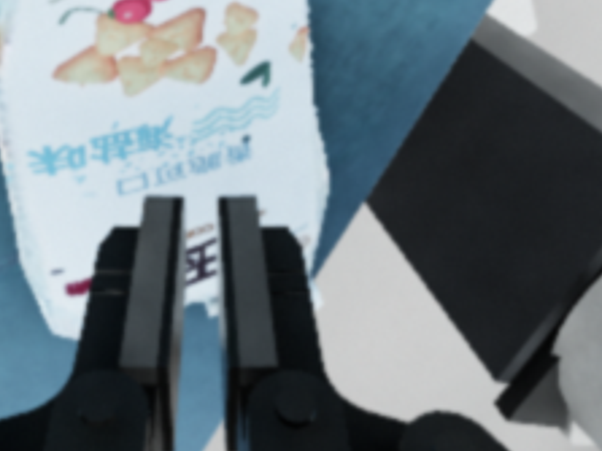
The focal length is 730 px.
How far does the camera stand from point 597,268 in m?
0.39

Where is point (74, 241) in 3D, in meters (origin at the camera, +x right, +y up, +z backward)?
(-0.078, -0.006, -0.244)

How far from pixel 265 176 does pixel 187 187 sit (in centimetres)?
2.7

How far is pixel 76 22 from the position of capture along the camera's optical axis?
19.5 cm

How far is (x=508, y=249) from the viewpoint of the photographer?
43.3 cm

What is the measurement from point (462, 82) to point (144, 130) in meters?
0.32

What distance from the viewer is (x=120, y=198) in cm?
23.4

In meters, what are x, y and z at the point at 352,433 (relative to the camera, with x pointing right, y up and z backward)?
(0.006, -0.026, -0.097)

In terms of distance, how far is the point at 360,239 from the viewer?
1346 millimetres

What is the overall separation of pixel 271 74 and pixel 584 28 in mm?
1140

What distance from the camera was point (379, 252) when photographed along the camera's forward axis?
1383 millimetres

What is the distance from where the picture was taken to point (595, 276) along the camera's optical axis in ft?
1.30

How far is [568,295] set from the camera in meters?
0.40

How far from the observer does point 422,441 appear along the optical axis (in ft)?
0.30

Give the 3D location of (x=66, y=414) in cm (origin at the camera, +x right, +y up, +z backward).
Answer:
(-2.9, -2.3, -8.9)

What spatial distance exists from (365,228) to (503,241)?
897 mm

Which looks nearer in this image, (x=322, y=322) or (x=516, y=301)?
(x=516, y=301)

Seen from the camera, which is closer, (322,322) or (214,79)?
(214,79)

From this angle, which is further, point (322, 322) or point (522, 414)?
point (322, 322)

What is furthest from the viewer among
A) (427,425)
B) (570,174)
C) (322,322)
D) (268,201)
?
(322,322)

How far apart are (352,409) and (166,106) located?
14.2cm

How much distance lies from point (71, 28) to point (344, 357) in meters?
1.38

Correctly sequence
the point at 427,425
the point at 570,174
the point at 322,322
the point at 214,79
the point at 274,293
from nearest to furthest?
the point at 427,425 → the point at 274,293 → the point at 214,79 → the point at 570,174 → the point at 322,322
